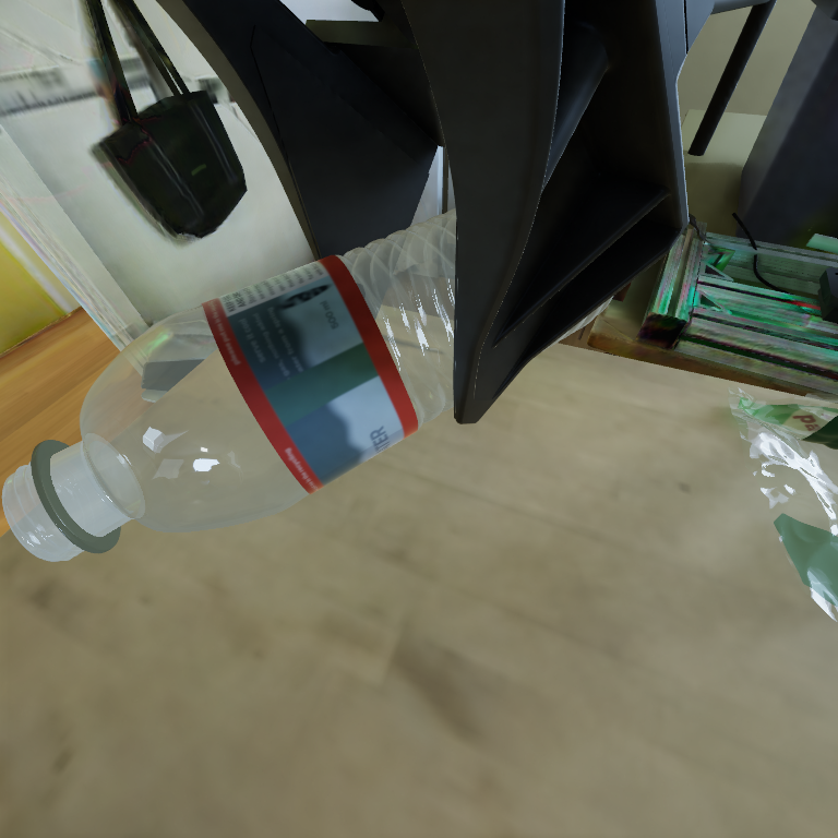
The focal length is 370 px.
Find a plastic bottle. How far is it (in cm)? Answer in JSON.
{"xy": [338, 378], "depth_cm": 9.3}
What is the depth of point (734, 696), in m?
0.134
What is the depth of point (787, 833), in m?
0.112
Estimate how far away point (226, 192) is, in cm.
137.0
